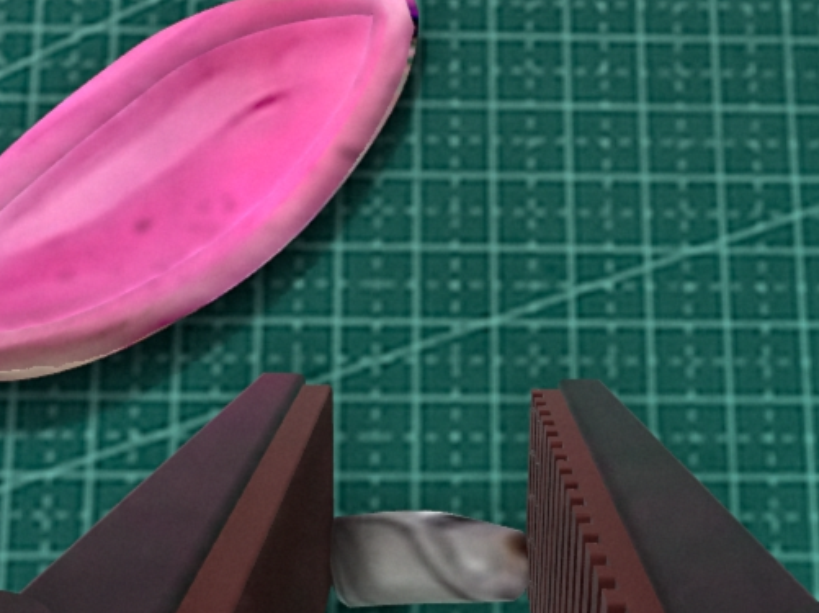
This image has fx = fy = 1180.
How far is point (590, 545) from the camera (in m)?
0.076
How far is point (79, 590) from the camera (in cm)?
6.4
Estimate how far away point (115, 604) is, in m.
0.063
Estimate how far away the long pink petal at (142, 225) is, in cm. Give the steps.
Actual size ≈ 3.0 cm
Edges: (54, 108), (202, 305)
Size in pixels = √((202 − 54)² + (305 − 108)²) = 246 px
Depth = focal length × actual size ÷ size in pixels = 1180 × 3.0 ÷ 246 = 14.4 cm
